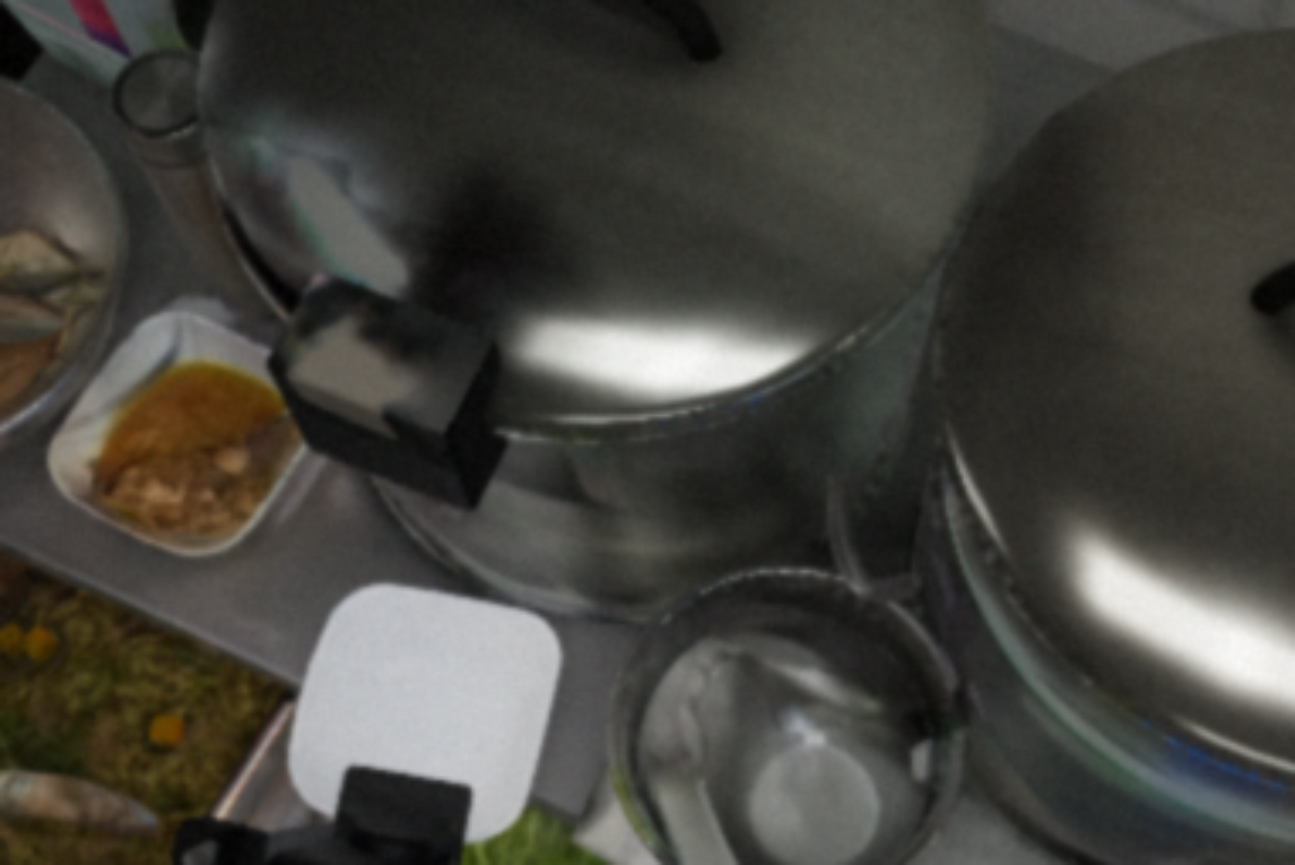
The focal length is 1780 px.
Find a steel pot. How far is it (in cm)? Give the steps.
Pixel: (811, 761)
Edge pixels: (627, 818), (945, 659)
Size in pixels = sqrt((945 - 627)^2 + (818 - 659)^2) = 356 px
Real size: about 20.0 cm
Depth = focal length * real size / size in pixels = 1780 * 20.0 / 356 = 100.0 cm
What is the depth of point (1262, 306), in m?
0.800
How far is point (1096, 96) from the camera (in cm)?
88.4
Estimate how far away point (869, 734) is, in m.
1.051
